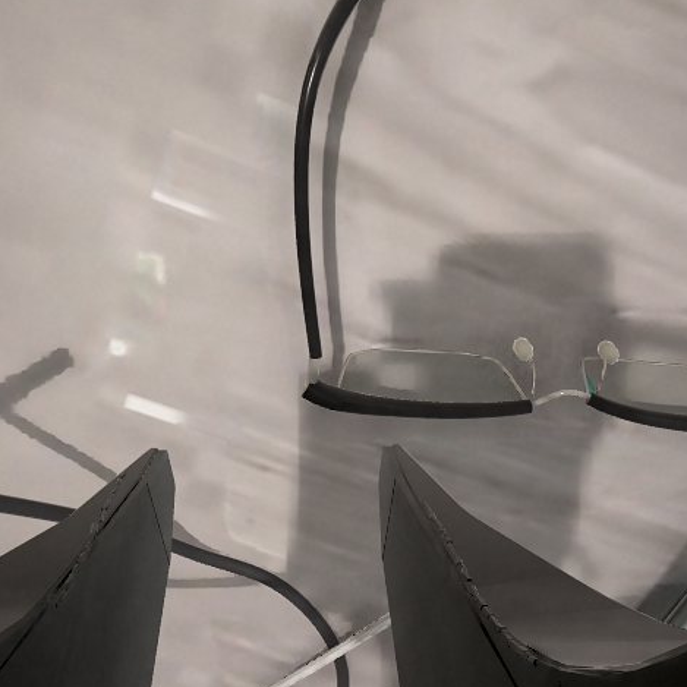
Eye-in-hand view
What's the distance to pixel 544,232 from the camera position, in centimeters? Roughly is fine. 25 cm, roughly.
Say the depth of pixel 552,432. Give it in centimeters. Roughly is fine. About 28 cm from the camera.
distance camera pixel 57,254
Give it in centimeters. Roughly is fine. Its depth is about 25 cm.
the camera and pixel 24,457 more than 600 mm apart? no
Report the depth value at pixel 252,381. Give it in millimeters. Maybe 274 mm.
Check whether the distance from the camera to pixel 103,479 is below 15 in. yes
